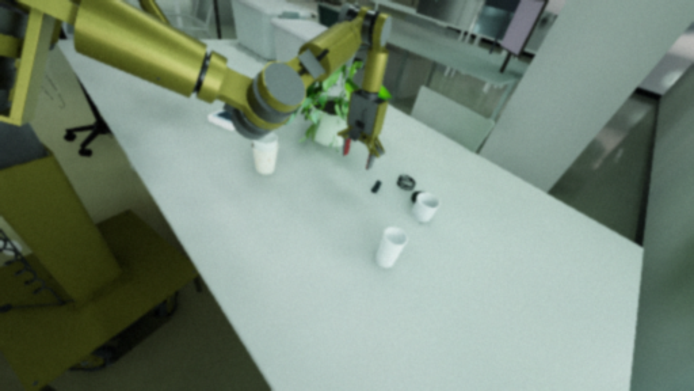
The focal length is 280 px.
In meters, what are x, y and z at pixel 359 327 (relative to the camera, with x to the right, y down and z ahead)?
(0.025, 0.261, 0.546)

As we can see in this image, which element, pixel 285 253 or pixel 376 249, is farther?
pixel 376 249

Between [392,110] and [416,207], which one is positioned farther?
[392,110]

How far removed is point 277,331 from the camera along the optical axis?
1.680 ft

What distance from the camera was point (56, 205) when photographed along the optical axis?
731 mm

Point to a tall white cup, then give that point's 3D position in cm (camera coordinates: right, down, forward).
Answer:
(389,251), at (9.7, 12.7, 62.6)

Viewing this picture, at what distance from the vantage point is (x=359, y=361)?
1.639ft

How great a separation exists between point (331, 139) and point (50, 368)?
107.0 centimetres

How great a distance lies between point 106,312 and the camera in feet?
2.99

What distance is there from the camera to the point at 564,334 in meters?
0.62

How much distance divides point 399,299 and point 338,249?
18.3 centimetres

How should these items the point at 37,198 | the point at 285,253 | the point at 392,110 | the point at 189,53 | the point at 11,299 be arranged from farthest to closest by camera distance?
the point at 392,110
the point at 11,299
the point at 37,198
the point at 285,253
the point at 189,53

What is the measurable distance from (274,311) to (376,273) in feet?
0.79

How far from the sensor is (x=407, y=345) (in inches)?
21.16

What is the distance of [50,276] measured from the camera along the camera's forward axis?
37.50 inches

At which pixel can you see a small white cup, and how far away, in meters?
(430, 204), 0.838 meters

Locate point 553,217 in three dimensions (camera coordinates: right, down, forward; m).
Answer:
(0.720, 0.078, 0.963)

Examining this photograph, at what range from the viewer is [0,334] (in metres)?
0.82

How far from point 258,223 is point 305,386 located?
0.38 meters
